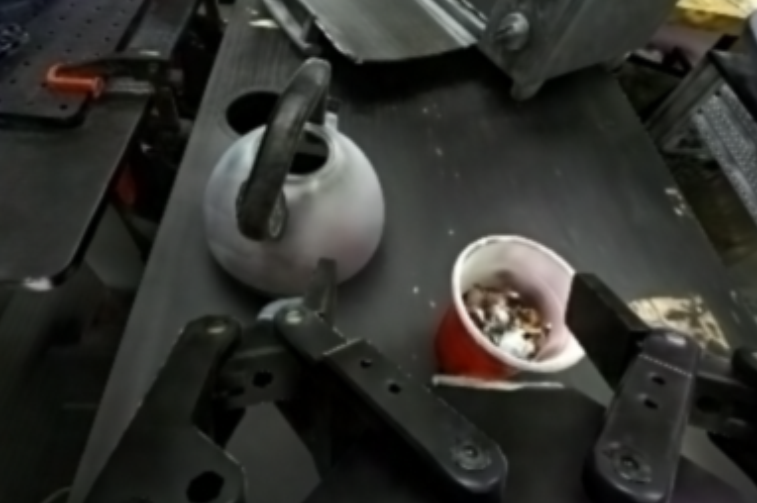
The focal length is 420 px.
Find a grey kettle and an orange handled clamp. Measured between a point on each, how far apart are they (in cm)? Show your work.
Grey kettle: at (324, 183), depth ≈ 26.9 cm
Orange handled clamp: at (141, 66), depth ≈ 37.1 cm
Offset in the image plane ≈ 20.2 cm
Depth offset = 37.1 − 26.9 = 10.2 cm
Total distance = √(offset in the image plane² + depth offset²) = √(20.2² + 10.2²) = 22.6 cm
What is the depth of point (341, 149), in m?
0.288
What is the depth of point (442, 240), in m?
0.365
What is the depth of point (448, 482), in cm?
6.4
